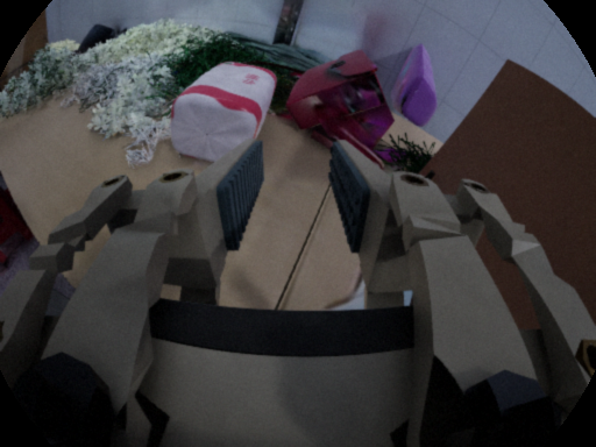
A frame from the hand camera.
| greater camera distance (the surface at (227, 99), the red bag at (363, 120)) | the red bag at (363, 120) |
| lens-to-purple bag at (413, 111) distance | 29.5 centimetres |
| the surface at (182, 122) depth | 20.2 centimetres |
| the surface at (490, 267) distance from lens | 11.5 centimetres |
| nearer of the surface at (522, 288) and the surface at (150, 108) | the surface at (522, 288) |
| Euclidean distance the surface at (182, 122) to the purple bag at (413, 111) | 32.3 centimetres |
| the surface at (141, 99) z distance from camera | 26.6 centimetres |
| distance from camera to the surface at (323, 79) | 30.8 centimetres |
